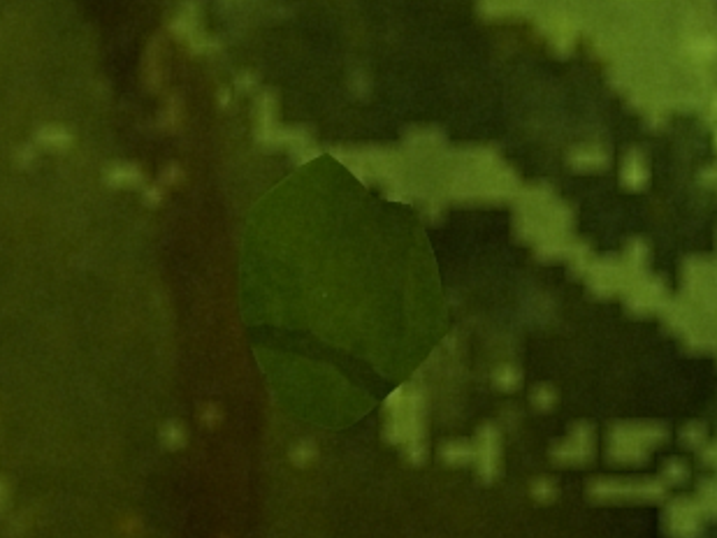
Operator: How far is the spot at <24, 121> from me, looking through this camera, in centimetres? Just the number.
Robot: 1.9
Operator: Less than 3.6 centimetres from the camera: is that where the spot at <205, 476> is?
Robot: Yep.
Operator: Please tell me the depth of the green tennis ball @ <163, 362> as seen from the camera. Report lengths in centimetres. Just the number.
Robot: 1.8
